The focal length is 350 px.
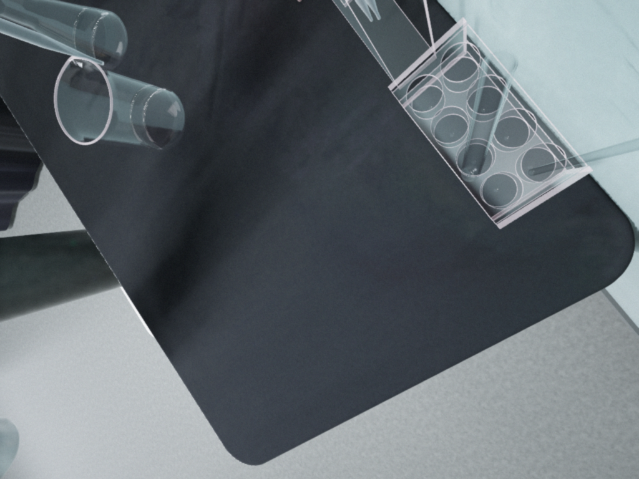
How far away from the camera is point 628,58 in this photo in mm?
157

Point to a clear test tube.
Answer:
(494, 87)

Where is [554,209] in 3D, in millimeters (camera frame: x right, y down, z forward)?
(225, -29, 334)

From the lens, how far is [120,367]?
1.766 meters

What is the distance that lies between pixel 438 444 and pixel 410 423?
109 mm

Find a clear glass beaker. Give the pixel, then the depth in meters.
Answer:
[113,103], 0.379 meters

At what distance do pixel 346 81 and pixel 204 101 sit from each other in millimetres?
200

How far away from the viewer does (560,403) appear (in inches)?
40.22

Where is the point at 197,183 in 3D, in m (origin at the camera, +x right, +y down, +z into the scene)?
(-0.173, -0.080, 0.493)

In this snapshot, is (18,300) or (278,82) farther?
(18,300)

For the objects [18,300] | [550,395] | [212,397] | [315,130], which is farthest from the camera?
[550,395]

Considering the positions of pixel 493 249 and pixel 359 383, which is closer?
pixel 493 249

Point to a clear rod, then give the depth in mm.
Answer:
(599, 155), 211 mm

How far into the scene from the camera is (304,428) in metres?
0.482

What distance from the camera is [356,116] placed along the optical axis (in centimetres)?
39.4

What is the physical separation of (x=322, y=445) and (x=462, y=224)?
4.265ft

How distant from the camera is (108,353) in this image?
1788 millimetres

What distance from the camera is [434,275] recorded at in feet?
1.265

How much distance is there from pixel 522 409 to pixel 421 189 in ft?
3.377

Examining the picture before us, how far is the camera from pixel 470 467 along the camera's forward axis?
1.151 m
